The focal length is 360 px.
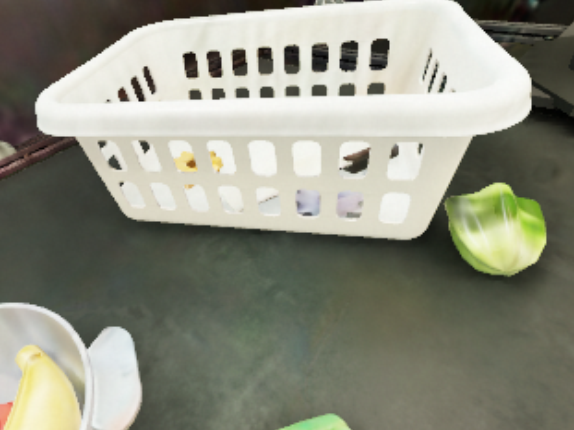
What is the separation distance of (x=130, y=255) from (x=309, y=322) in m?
0.13

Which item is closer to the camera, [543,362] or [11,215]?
[543,362]

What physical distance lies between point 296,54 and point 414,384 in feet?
1.53

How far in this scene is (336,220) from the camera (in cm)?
24.6

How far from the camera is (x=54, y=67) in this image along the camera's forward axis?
0.34m

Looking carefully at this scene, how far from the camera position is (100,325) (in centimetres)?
21.2

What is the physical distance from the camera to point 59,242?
0.26 m

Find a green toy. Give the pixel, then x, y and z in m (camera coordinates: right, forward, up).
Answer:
[501,240], at (0.106, 0.220, -0.011)

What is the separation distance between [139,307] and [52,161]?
0.784 feet

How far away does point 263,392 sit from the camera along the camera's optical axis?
0.622 feet

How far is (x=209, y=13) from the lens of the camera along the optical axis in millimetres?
470

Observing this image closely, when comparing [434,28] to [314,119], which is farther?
[434,28]

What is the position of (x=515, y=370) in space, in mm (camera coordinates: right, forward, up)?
(100, 203, -69)

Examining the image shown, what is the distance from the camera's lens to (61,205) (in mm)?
296

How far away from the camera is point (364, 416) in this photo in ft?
0.60

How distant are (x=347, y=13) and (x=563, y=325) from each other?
25.3 centimetres

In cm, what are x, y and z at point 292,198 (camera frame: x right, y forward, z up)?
(-0.2, 23.3, 1.2)

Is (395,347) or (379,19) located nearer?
(395,347)

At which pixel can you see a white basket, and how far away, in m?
(493,91), 0.167 m
